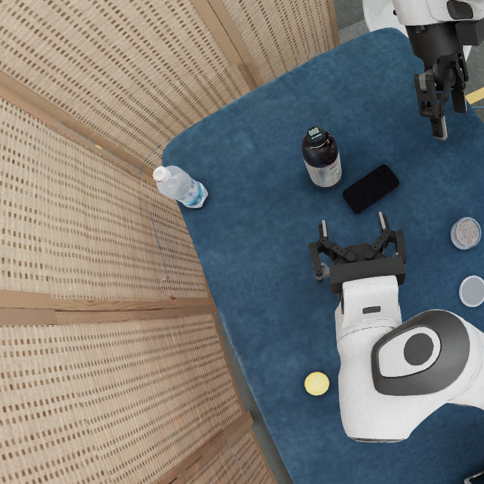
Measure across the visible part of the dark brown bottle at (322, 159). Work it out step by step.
True size ≈ 6.0 cm
Edges: (305, 164), (339, 156)
Size in the image = sqrt((339 - 305)^2 + (164 - 156)^2) = 35 px
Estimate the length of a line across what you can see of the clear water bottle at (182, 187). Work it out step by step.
True size ≈ 5.4 cm
Edges: (176, 199), (189, 176)
Size in the image = sqrt((189 - 176)^2 + (199 - 176)^2) = 26 px
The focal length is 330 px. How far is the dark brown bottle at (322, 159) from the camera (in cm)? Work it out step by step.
Depth = focal length * true size / size in the image = 330 * 6.0 / 35 = 56.6 cm
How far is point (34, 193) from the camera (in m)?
0.655
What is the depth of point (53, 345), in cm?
58.2
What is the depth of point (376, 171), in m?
0.593
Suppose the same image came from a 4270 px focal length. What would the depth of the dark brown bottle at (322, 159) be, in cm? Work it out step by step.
Depth = focal length * true size / size in the image = 4270 * 6.0 / 35 = 732.0 cm
